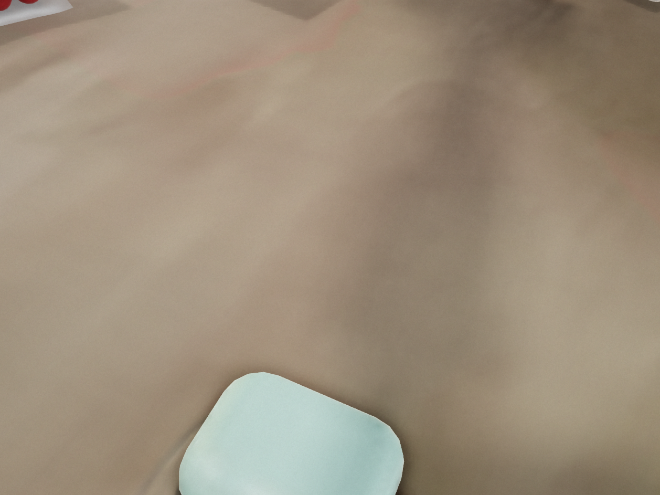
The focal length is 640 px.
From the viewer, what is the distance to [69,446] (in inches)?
7.10

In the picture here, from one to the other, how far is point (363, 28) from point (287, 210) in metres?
0.154

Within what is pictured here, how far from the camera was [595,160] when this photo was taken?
0.928 feet

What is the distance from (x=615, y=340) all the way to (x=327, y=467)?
11.5 cm

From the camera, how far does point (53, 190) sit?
0.829ft

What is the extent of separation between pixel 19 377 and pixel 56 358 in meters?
0.012

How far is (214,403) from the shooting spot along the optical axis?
0.192 m

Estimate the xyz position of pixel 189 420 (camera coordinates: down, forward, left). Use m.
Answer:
(0.051, 0.188, 0.041)

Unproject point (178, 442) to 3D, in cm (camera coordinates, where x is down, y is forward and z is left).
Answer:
(5.6, 18.3, 4.3)

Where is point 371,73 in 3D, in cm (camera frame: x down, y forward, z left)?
(-8.8, 32.4, -2.1)

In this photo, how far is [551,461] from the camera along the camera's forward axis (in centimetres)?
18.4

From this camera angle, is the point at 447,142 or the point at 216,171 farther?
the point at 447,142

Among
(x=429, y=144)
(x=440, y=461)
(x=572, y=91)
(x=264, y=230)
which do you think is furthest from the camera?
(x=572, y=91)

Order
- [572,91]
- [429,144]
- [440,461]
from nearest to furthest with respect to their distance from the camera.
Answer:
[440,461]
[429,144]
[572,91]

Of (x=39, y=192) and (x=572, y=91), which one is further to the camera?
(x=572, y=91)

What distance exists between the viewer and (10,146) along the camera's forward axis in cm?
27.0

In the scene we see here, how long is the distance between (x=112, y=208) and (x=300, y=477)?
0.457 ft

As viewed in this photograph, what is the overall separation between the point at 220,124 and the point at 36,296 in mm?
113

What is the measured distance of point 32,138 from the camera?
27.4 centimetres

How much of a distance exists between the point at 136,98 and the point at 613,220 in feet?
0.711

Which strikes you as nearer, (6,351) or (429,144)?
(6,351)

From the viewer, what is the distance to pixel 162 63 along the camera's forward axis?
32.1 centimetres

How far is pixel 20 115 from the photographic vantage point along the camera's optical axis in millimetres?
285
